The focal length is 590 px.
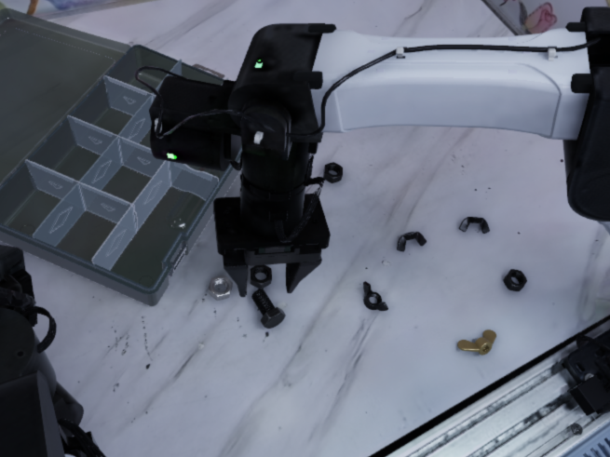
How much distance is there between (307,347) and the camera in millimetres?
636

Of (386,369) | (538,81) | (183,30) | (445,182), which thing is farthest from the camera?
(183,30)

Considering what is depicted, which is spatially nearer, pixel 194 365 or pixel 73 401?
pixel 73 401

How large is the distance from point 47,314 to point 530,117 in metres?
0.333

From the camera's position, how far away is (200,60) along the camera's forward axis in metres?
0.835

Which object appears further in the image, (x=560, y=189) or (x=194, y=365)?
(x=560, y=189)

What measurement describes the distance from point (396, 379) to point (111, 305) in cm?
30.7

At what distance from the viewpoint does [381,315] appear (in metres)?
0.667

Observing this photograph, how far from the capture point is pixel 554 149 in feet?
2.769

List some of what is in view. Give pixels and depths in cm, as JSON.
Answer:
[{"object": "black screw", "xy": [264, 304], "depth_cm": 63.6}]

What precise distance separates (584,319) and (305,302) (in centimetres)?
33.7

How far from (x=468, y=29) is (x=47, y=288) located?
744 millimetres

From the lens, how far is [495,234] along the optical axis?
0.748 meters

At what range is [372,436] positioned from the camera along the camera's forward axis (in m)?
0.597

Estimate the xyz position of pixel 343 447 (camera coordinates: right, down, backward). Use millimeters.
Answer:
(38, 213, -588)

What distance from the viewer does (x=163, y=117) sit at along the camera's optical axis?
473 millimetres

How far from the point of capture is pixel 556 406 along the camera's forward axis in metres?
0.652

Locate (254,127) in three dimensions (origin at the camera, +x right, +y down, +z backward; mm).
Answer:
(-35, -71, -416)
